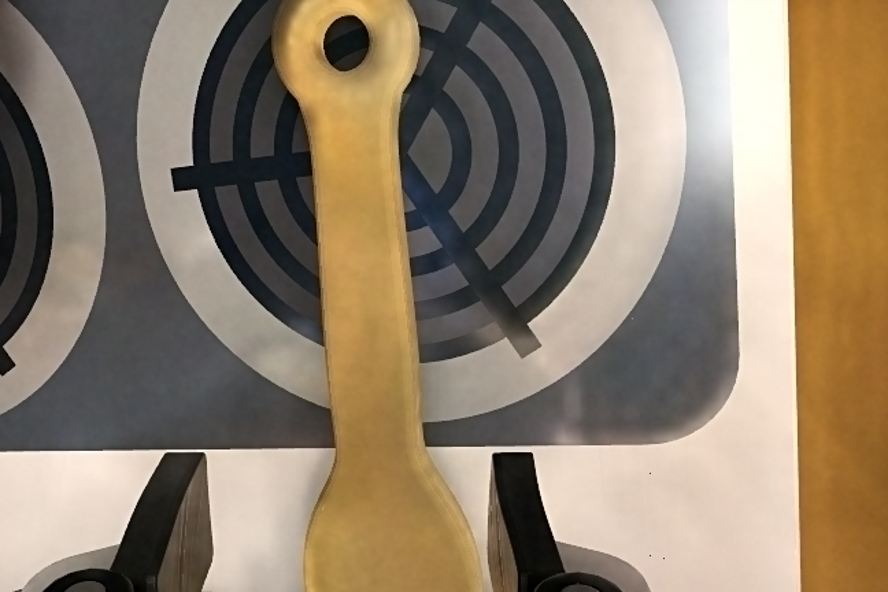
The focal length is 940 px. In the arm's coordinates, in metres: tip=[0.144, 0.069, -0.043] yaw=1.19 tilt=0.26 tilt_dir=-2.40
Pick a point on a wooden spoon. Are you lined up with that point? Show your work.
Wooden spoon: at (424, 531)
Going straight down, the gripper lands at: (398, 434)
Offset right in the image ≈ 0.005 m
Offset up in the image ≈ -0.022 m
Image right, in the arm's axes = (cos(yaw), sin(yaw)) = (cos(1.19), sin(1.19)) = (0.372, 0.928)
Image up, in the arm's axes = (-sin(yaw), cos(yaw)) = (-0.928, 0.372)
Move = offset right × image right + offset up × image up = 0.005 × (0.372, 0.928) + (-0.022) × (-0.928, 0.372) = (0.022, -0.004) m
New position = tip + move = (0.144, 0.069) + (0.022, -0.004) = (0.166, 0.065) m
Distance to move = √(0.022² + (-0.004)²) = 0.022 m
Lined up (within 0.02 m)? 0.022 ≥ 0.02, so no
